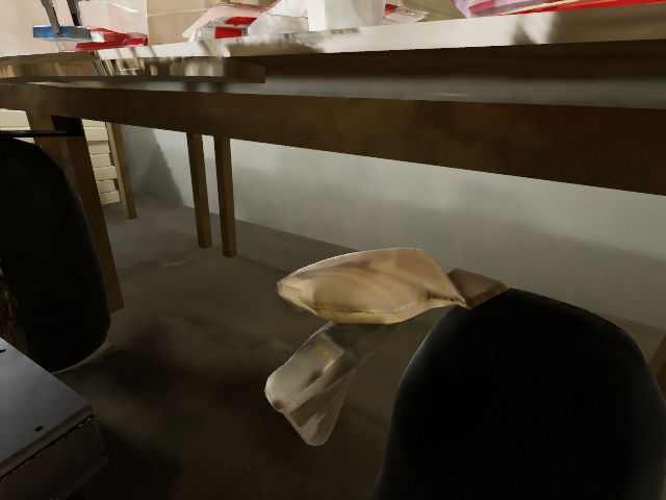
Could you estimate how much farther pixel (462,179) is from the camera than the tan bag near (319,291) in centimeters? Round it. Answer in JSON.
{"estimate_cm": 149}
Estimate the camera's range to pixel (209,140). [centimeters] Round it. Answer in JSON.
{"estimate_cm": 240}
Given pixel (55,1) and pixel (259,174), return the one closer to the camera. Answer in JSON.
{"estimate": "pixel (55,1)"}
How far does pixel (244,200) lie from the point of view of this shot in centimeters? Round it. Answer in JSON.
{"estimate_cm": 243}
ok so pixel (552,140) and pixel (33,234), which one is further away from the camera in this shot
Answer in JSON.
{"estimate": "pixel (33,234)"}
